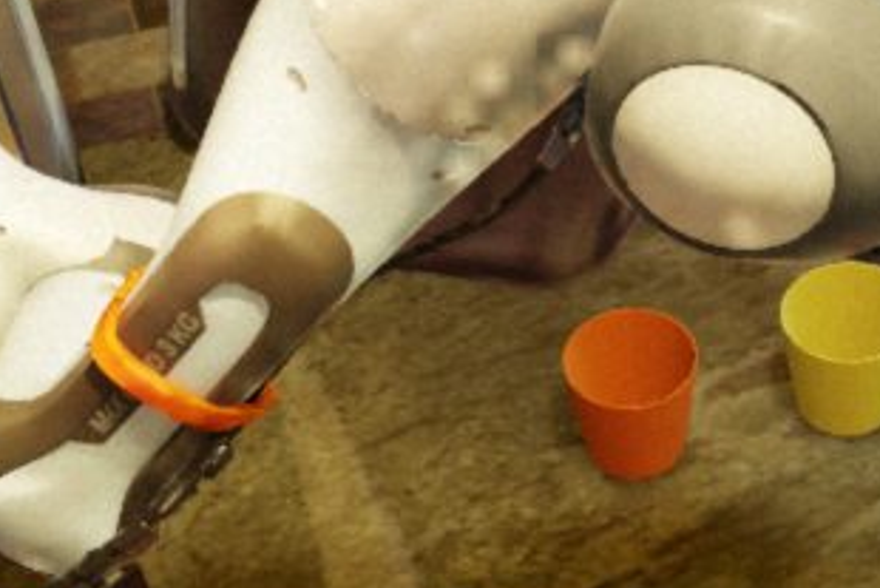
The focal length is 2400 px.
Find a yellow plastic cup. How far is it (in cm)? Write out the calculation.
Pixel: (875, 311)
Edge pixels: (841, 264), (869, 431)
Apparent size = √((869 − 841)² + (431 − 264)²) = 169 px
True size ≈ 10.0 cm
Distance = focal length × true size ÷ apparent size = 2400 × 10.0 ÷ 169 = 142.0 cm
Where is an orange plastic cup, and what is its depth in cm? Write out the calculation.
Pixel: (614, 367)
Edge pixels: (630, 310), (630, 480)
Apparent size = 480 − 310 = 170 px
True size ≈ 10.1 cm
Distance = focal length × true size ÷ apparent size = 2400 × 10.1 ÷ 170 = 142.6 cm
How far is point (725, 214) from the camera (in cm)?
71.9
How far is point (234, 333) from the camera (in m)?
0.907
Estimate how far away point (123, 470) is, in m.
0.979
